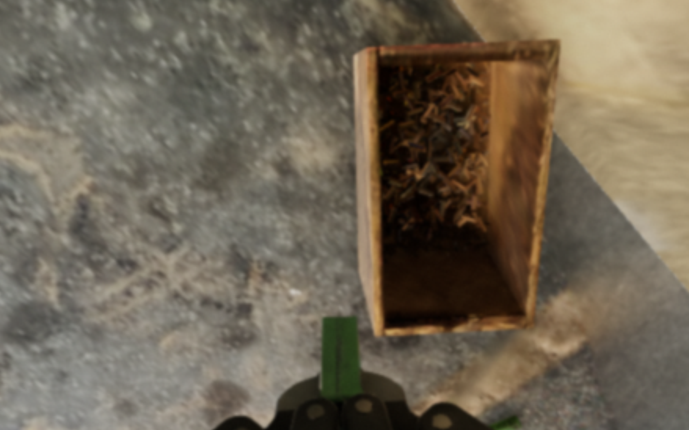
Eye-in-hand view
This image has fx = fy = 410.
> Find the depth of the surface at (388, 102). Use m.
The camera is separated from the surface at (388, 102) by 0.294 m.
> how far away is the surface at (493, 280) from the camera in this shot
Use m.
The photo places the surface at (493, 280) at a depth of 0.316 m.
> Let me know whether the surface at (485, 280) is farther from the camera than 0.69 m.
nope
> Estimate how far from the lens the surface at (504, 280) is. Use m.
The depth of the surface at (504, 280) is 0.315 m.
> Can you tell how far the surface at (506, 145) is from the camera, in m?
From where the picture was taken, the surface at (506, 145) is about 0.288 m away.
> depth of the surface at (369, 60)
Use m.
Seen from the camera, the surface at (369, 60) lies at a depth of 0.215 m.
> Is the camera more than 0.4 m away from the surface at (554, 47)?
nope
